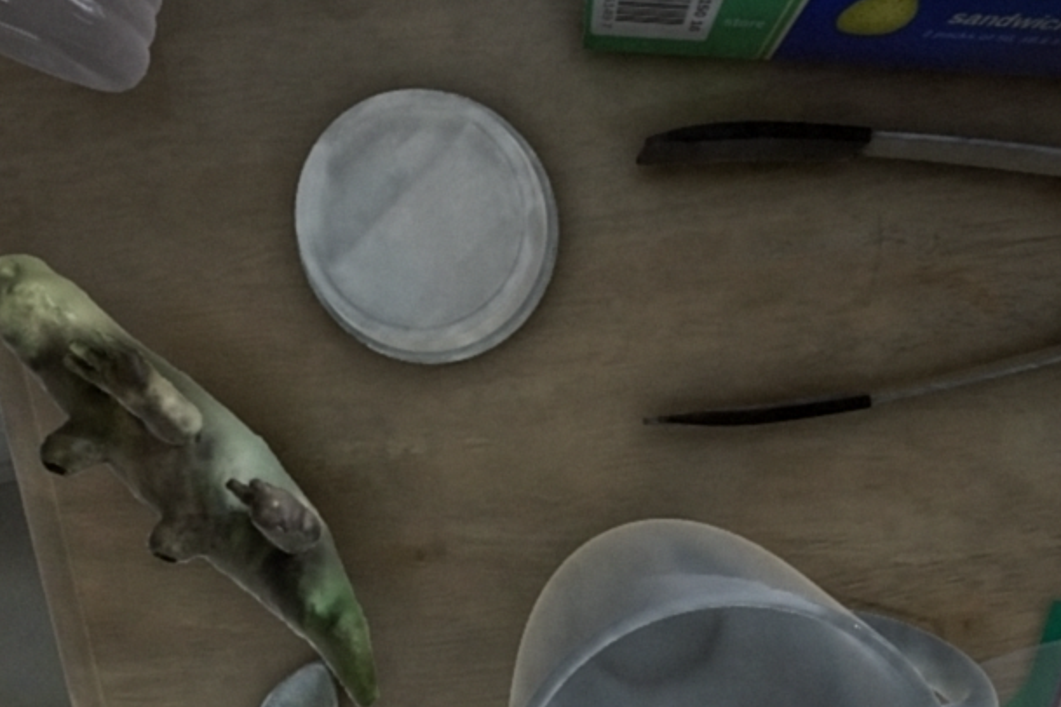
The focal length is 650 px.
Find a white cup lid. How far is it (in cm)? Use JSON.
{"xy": [455, 230], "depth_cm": 20.3}
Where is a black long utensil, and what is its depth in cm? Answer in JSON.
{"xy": [694, 147], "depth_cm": 20.1}
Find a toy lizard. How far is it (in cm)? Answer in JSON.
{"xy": [143, 406], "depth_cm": 17.3}
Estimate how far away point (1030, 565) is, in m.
0.239
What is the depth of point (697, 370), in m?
0.230
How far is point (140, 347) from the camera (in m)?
0.194
